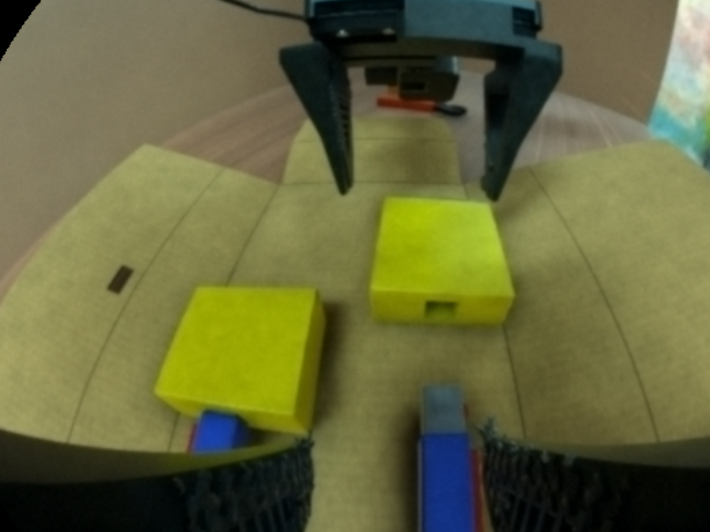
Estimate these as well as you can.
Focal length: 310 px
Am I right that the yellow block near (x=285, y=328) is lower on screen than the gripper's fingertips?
No.

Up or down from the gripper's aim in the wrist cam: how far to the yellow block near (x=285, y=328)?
It's 1.1 inches up.

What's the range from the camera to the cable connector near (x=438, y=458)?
Roughly 3.4 inches from the viewpoint.

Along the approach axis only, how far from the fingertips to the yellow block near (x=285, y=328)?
2.0 inches forward.

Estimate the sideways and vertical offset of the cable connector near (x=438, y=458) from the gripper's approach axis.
Shift 0.5 inches right and 0.5 inches down.

